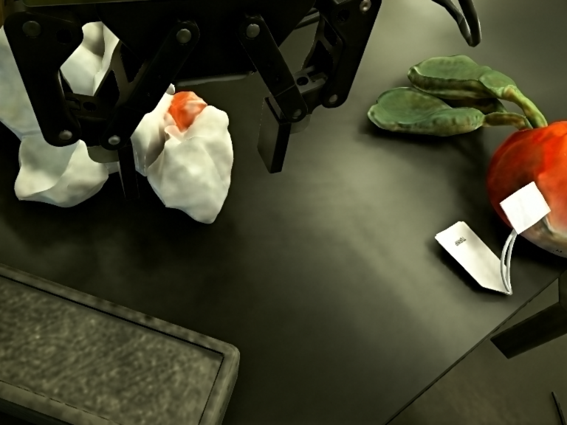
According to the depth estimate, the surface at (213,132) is 26.6 cm from the camera.
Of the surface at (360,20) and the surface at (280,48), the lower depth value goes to the surface at (360,20).
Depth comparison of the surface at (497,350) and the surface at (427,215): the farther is the surface at (497,350).
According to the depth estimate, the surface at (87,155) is 25.4 cm from the camera.
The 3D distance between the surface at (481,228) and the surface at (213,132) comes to 18.1 cm.
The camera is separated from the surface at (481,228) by 31.9 cm.
